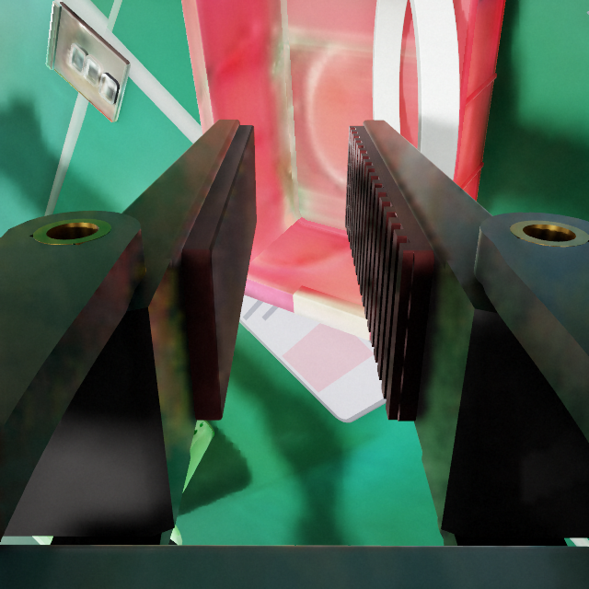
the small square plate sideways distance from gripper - 113 mm left
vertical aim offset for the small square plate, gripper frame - 7 mm up
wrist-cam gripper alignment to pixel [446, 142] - 36 mm right and 2 mm up
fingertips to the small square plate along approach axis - 209 mm
